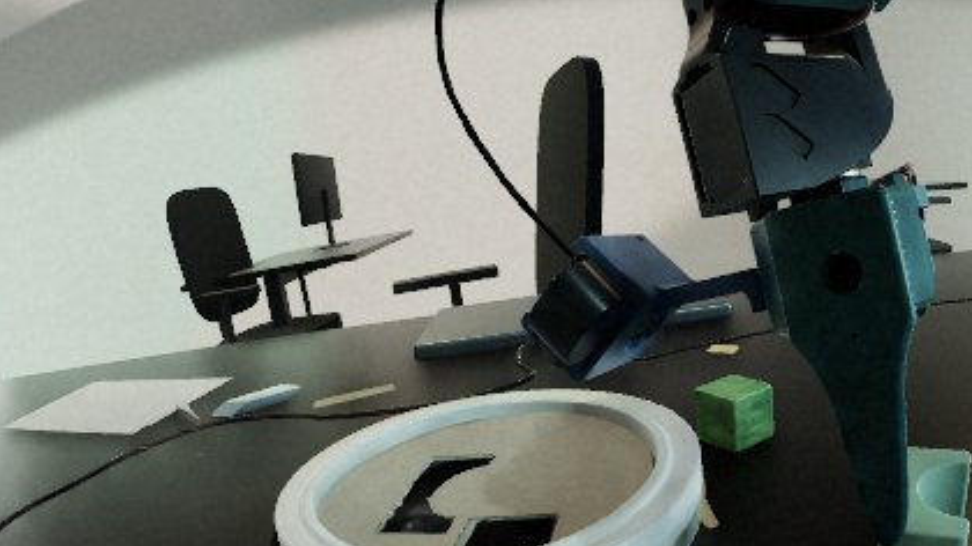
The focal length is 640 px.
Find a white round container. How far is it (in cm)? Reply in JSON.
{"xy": [556, 496], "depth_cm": 24.5}
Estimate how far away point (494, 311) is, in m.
0.659
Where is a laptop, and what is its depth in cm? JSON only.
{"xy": [470, 322], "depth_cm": 61.7}
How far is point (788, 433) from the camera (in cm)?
31.7
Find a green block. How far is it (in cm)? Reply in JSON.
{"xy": [748, 422], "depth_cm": 30.4}
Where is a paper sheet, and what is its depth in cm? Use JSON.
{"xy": [82, 408], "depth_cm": 53.7}
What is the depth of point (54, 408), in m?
0.551
